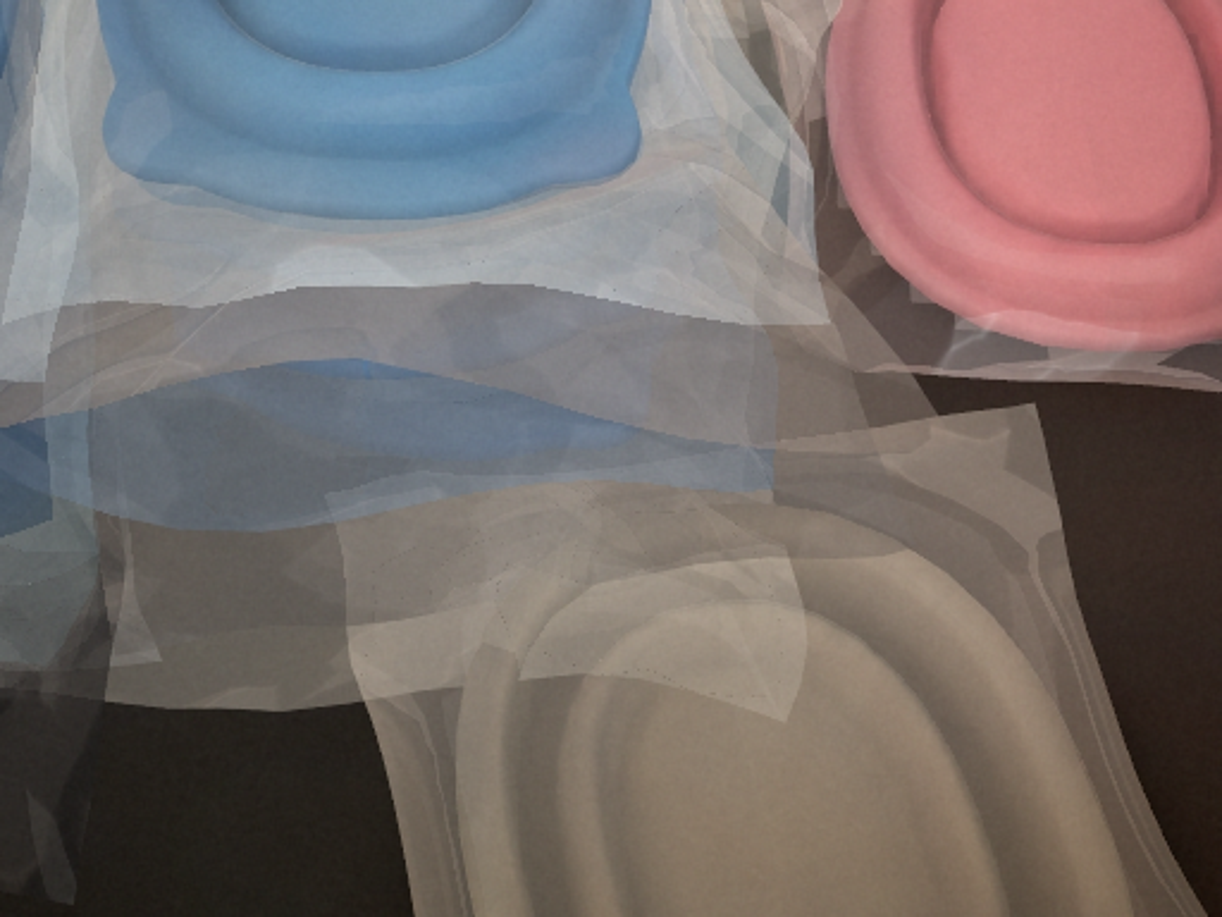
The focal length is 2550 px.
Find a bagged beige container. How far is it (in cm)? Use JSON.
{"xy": [712, 645], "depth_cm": 40.4}
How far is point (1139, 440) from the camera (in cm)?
46.5
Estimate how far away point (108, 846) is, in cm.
39.1
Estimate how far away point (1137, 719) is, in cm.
42.0
